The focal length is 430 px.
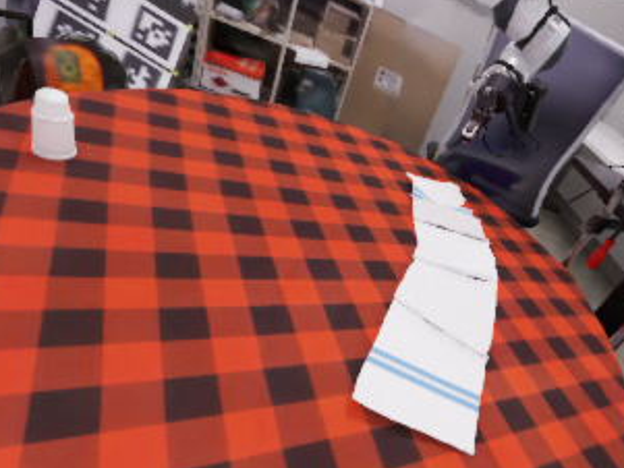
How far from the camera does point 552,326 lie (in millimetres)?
596

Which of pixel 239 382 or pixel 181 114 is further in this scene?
pixel 181 114

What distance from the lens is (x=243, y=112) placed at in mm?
871

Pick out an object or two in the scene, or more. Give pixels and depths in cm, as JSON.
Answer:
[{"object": "white cloth", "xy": [421, 336], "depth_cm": 48.7}, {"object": "small white container", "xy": [54, 129], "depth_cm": 59.2}]

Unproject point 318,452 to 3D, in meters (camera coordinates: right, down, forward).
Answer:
(0.010, 0.187, 0.376)

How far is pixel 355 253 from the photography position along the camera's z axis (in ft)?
2.02

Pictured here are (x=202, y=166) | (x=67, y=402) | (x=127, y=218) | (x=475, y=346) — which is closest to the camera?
(x=67, y=402)

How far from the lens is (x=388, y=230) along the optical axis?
68.6cm

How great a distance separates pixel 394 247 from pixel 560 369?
299 millimetres

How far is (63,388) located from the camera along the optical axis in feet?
1.27

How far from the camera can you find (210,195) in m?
0.64

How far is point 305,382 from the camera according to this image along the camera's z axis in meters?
0.43

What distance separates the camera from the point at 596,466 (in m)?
0.41

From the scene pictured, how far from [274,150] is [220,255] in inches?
11.79

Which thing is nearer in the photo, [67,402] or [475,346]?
[67,402]

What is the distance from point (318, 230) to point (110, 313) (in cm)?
27.0

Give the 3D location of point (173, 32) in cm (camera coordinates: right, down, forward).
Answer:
(-55.0, -88.2, 220.0)

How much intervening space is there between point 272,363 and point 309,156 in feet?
1.50
